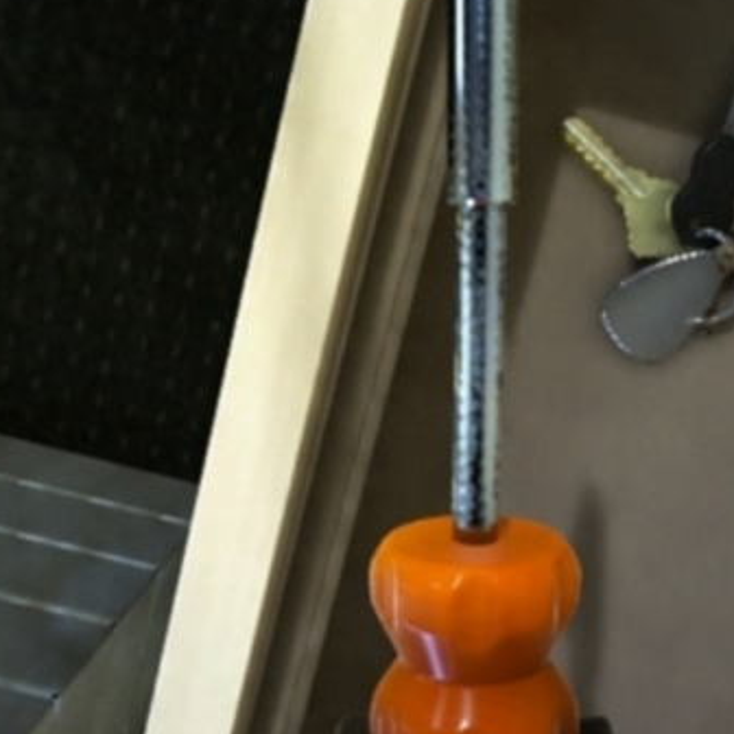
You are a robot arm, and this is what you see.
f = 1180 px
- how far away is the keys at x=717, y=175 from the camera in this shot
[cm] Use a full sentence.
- From the viewpoint of this photo, the keys at x=717, y=175 are 32.7 centimeters away.
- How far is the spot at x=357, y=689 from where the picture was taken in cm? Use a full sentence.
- The camera sees the spot at x=357, y=689 at a depth of 37.2 centimeters.
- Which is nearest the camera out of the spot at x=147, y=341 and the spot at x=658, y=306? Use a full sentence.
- In the comparison between the spot at x=147, y=341 and the spot at x=658, y=306, the closer to the camera is the spot at x=658, y=306.
